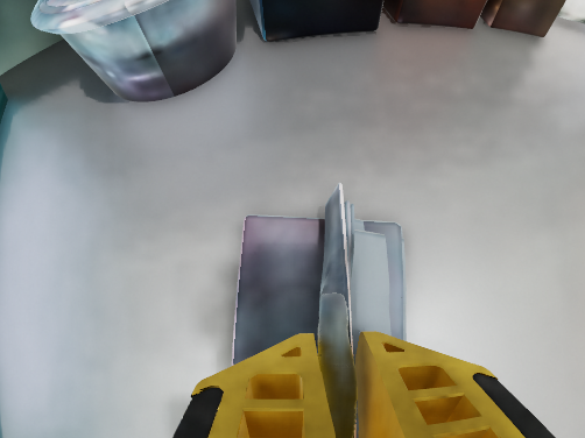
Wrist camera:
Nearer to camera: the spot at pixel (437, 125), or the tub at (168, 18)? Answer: The tub at (168, 18)
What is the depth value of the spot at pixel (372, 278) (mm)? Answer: 147 millimetres
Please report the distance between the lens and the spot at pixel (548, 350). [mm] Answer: 138 millimetres
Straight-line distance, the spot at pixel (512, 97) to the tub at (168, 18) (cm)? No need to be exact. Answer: 24 centimetres
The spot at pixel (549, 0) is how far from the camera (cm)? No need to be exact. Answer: 21 centimetres
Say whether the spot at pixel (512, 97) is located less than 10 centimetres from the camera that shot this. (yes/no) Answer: No
